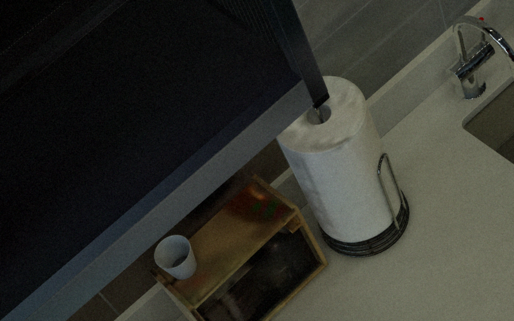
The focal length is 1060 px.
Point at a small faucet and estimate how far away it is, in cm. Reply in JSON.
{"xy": [468, 81], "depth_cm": 198.6}
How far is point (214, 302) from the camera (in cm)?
175.8
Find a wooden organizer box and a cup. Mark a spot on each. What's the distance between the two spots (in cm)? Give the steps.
Wooden organizer box: at (283, 257), depth ≈ 181.7 cm
Cup: at (174, 250), depth ≈ 175.6 cm
Difference across the image ≈ 18.3 cm
Depth difference = 181.7 - 175.6 = 6.1 cm
Straight-line distance = sqrt(difference across the image^2 + depth difference^2) = sqrt(18.3^2 + 6.1^2) = 19.3 cm
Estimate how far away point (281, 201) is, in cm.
177.2
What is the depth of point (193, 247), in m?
1.777
